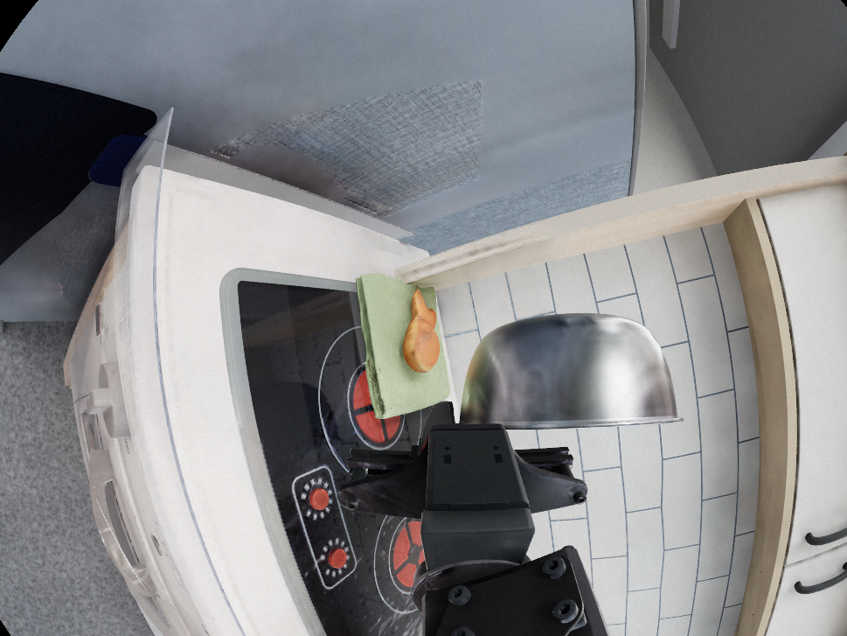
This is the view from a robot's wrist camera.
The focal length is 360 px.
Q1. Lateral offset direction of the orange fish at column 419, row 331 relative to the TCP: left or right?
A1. Left

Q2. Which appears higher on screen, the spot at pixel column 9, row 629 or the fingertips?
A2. The fingertips

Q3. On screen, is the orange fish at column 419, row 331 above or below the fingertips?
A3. Above

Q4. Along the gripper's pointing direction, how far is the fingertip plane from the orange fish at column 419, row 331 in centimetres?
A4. Approx. 7.3 cm

